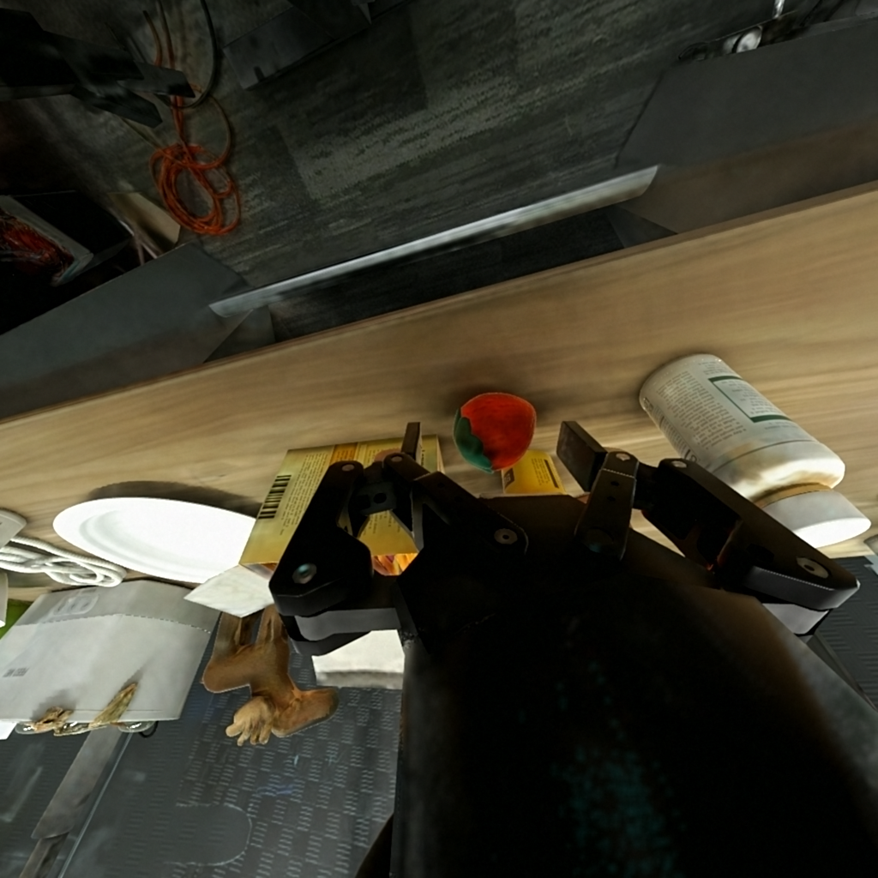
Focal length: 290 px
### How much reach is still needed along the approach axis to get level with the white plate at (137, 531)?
about 7.3 cm

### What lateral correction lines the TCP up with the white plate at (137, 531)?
left by 33.9 cm

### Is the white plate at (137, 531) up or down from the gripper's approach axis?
down

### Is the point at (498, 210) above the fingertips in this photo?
yes

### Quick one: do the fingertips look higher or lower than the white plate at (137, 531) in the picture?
higher

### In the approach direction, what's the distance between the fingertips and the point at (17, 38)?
about 14.3 cm

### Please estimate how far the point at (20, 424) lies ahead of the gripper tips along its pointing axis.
about 2.2 cm

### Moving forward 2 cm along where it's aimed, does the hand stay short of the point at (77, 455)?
yes

